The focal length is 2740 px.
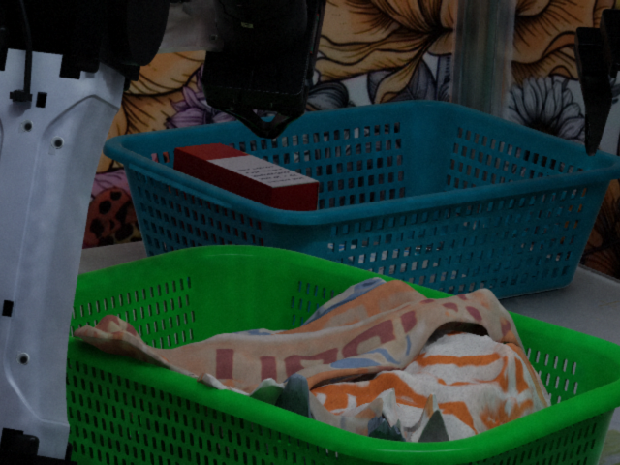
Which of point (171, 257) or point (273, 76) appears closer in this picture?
point (273, 76)

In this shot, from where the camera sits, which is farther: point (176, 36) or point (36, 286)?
point (176, 36)

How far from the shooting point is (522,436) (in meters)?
1.556

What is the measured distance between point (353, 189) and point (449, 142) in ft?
0.312

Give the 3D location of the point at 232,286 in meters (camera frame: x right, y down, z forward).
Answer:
(-0.053, 0.037, 1.876)

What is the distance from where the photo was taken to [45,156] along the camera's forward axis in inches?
52.34

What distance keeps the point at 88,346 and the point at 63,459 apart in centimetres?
30.9

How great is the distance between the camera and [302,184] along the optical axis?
2025 mm

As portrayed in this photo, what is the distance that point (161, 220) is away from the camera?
2.097 metres

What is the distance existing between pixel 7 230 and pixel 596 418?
0.467 m

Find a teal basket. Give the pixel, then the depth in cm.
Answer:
(423, 118), 230.8 cm

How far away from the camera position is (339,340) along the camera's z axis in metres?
1.699

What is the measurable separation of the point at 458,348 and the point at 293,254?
0.752ft

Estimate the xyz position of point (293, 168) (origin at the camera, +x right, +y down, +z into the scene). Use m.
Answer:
(-0.014, -0.052, 2.233)

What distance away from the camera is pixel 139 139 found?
2142 mm

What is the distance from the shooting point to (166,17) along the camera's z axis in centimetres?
138.1

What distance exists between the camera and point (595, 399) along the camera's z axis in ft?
5.293

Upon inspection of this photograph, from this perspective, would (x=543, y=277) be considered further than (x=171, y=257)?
Yes
